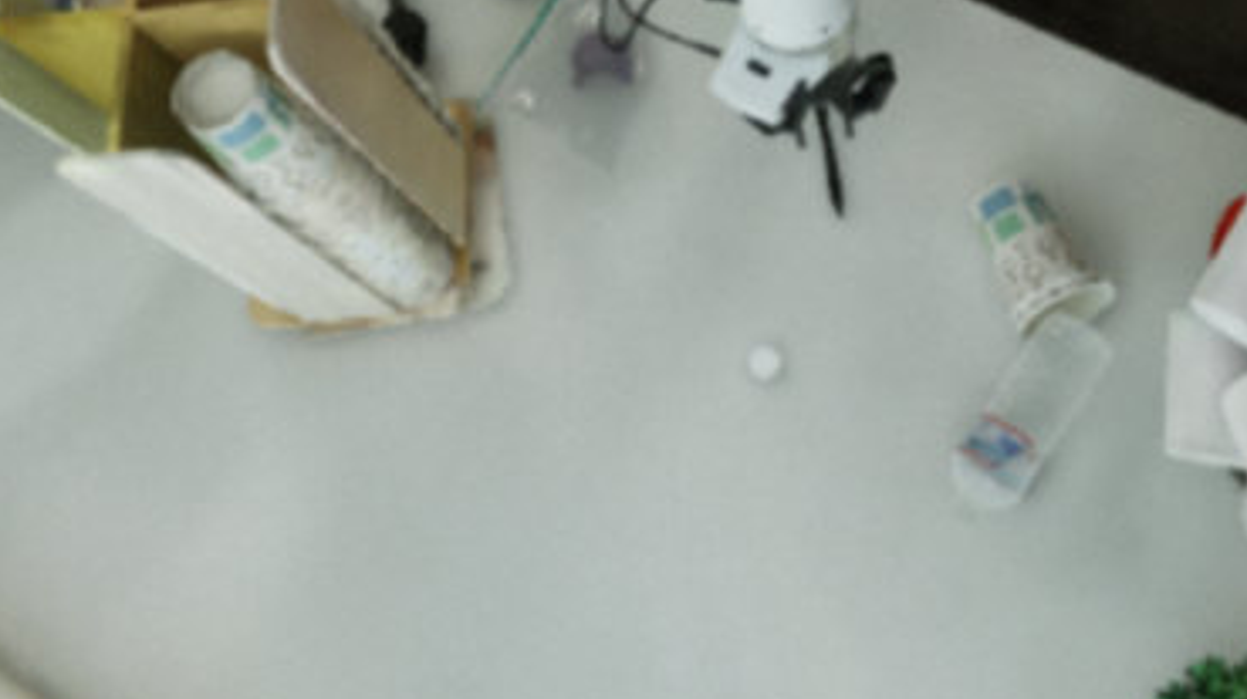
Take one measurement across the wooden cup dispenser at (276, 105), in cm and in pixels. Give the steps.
Actual span ≈ 22.4 cm
Endpoints: (165, 239), (351, 17)
Apparent span = sqrt((351 - 165)^2 + (239 - 17)^2) = 290 px
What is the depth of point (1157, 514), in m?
1.16
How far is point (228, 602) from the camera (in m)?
1.28
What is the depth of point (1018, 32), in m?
1.33
